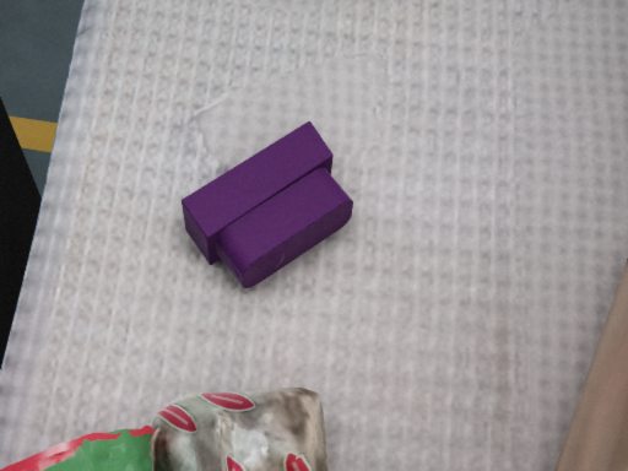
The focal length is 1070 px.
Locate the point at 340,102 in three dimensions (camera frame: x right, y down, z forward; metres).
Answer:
(0.012, -0.059, 0.473)

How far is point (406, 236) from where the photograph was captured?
17.55 inches

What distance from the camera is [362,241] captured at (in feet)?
1.46

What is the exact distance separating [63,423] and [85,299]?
5.1cm

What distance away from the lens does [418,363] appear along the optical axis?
42.1 cm

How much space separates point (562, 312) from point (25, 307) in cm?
21.6

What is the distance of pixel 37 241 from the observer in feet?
1.43

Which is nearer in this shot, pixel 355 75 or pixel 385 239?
pixel 385 239

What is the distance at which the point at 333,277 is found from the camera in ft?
1.43

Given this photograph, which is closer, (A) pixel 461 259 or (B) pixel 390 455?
(B) pixel 390 455

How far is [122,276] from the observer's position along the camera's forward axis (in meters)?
0.43

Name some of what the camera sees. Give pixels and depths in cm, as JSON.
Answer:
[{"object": "purple toy block", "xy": [275, 202], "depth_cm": 42.1}]

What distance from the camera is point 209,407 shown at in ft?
1.18

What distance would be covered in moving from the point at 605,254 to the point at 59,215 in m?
0.23

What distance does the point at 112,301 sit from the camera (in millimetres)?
426

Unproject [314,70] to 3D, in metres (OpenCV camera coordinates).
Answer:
(0.000, -0.074, 0.480)

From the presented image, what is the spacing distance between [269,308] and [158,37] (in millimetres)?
141

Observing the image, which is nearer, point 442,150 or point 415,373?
point 415,373
